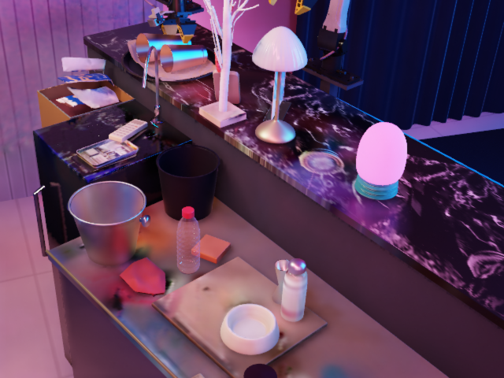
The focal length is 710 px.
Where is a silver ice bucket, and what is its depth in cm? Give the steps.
Location: (92, 213)
Opposite edges: (97, 182), (130, 258)
Apparent size = sqrt((130 - 97)**2 + (258 - 182)**2) = 83 px
Actual size ~ 22.1 cm
Depth = focal length * actual size / apparent size = 710 * 22.1 / 83 = 189.0 cm
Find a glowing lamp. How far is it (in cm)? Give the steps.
Location: (374, 146)
Opposite edges: (374, 199), (387, 123)
Apparent size = sqrt((387 - 374)**2 + (199 - 123)**2) = 77 px
Actual size ~ 19.0 cm
Depth = focal length * actual size / apparent size = 710 * 19.0 / 77 = 175.2 cm
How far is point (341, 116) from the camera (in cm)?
208.2
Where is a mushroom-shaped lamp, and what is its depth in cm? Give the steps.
Location: (283, 42)
Opposite edges: (279, 26), (279, 144)
Apparent size = 144 - 26 = 118 px
Actual size ~ 31.6 cm
Depth = focal length * actual size / apparent size = 710 * 31.6 / 118 = 190.1 cm
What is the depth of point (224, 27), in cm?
188.7
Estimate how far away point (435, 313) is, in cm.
156.9
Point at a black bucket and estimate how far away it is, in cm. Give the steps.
Location: (194, 183)
Opposite edges: (160, 182), (215, 182)
Apparent size = 215 - 160 = 55 px
Actual size ~ 15.5 cm
Depth = focal length * actual size / apparent size = 710 * 15.5 / 55 = 200.1 cm
